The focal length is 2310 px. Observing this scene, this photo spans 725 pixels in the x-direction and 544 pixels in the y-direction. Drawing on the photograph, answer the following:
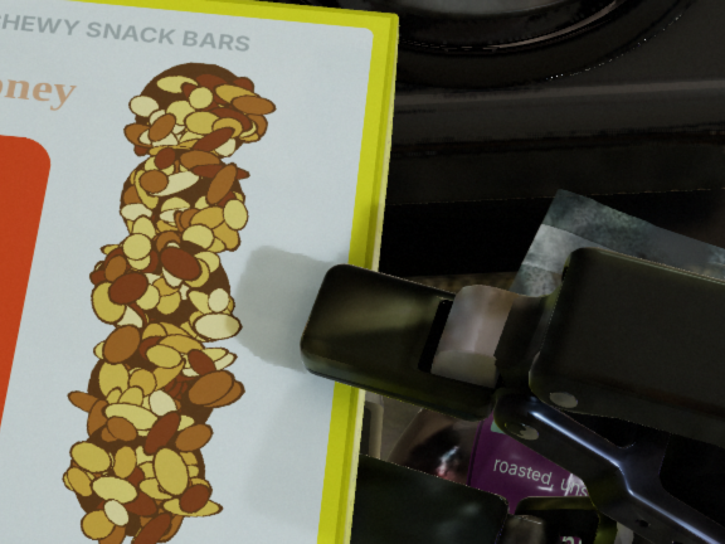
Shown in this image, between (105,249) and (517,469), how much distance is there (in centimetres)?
31.4

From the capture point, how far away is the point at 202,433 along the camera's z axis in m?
0.444

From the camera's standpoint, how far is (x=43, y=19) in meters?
0.493

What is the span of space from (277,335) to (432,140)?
1.209 ft

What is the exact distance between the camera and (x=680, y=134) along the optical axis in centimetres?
82.1

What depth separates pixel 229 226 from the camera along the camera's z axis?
1.536ft

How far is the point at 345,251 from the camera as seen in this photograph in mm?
466

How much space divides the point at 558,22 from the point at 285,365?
435 millimetres

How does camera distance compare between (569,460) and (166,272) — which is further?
(166,272)

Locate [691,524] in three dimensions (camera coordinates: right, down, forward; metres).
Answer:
(0.061, 0.047, 0.429)

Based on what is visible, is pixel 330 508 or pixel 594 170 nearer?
pixel 330 508

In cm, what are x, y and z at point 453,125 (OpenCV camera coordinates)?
(3.2, -5.2, 81.9)

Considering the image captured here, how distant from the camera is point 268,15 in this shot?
0.495 m

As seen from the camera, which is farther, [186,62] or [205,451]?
[186,62]

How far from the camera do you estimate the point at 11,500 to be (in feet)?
1.431

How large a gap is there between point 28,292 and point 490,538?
0.116 meters

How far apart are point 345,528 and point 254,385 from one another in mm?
34

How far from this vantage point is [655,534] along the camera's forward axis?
433 mm

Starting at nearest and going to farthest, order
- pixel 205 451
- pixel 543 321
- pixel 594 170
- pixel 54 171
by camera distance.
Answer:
pixel 543 321
pixel 205 451
pixel 54 171
pixel 594 170

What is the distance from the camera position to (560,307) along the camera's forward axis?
0.408 m

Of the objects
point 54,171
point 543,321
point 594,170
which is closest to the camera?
point 543,321

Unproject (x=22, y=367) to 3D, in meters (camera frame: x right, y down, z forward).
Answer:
(-0.066, 0.018, 0.451)
